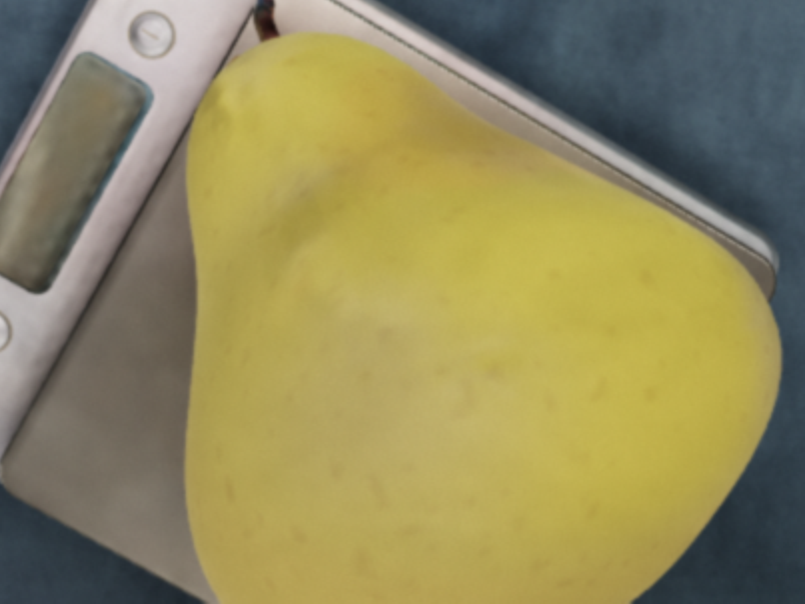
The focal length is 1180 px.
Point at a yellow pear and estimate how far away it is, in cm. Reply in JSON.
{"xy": [364, 295], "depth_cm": 13.0}
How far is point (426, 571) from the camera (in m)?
0.125
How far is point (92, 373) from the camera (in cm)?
19.8
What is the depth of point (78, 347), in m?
0.198
